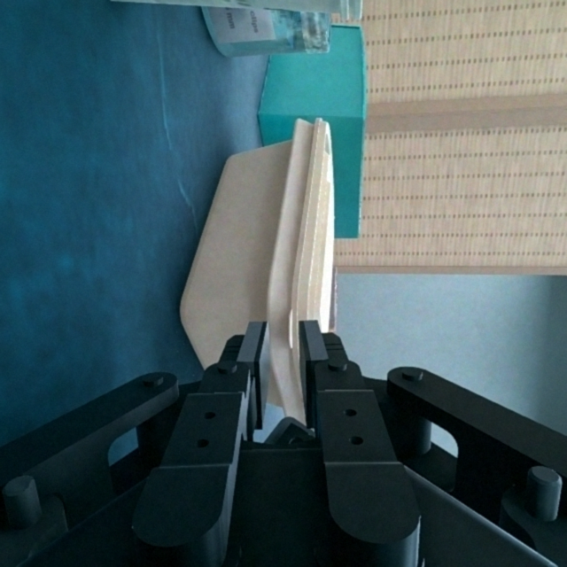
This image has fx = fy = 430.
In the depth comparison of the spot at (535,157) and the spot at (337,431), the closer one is the spot at (337,431).
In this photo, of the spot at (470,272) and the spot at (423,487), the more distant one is the spot at (470,272).
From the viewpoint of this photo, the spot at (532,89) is 1193 mm away.
